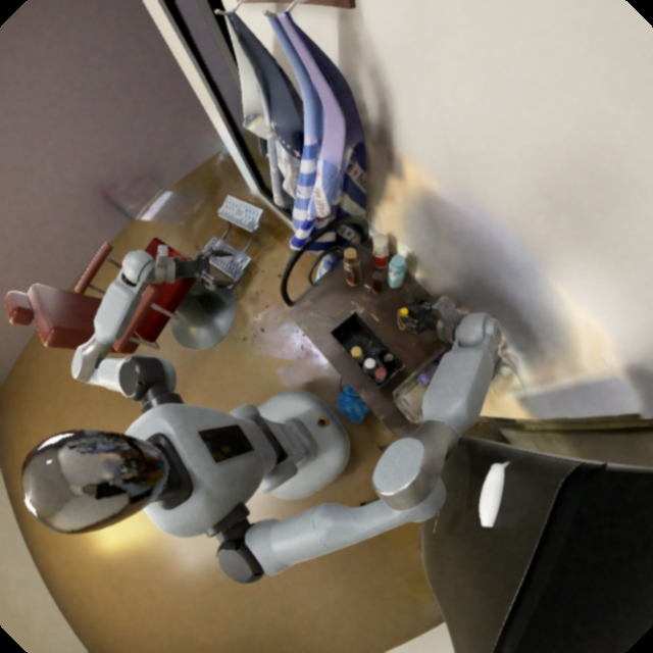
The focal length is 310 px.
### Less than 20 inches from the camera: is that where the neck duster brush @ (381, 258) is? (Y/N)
N

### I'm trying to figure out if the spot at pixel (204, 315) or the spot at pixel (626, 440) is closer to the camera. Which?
the spot at pixel (626, 440)

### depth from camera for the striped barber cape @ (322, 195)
23.7 inches

